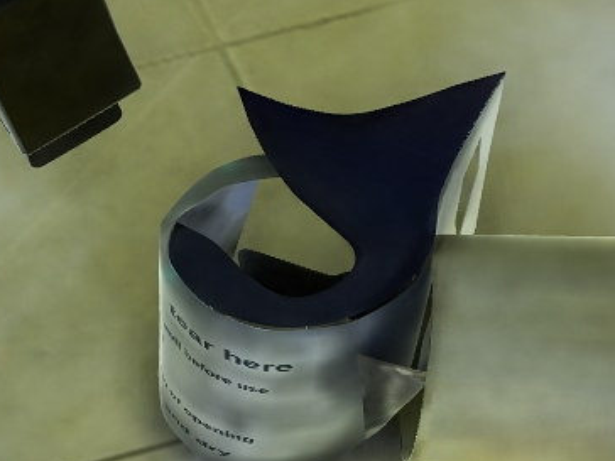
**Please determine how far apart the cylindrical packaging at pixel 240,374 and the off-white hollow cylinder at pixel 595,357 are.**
Around 0.08 m

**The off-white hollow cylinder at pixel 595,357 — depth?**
Around 1.07 m

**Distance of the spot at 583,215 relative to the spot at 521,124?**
Around 0.03 m

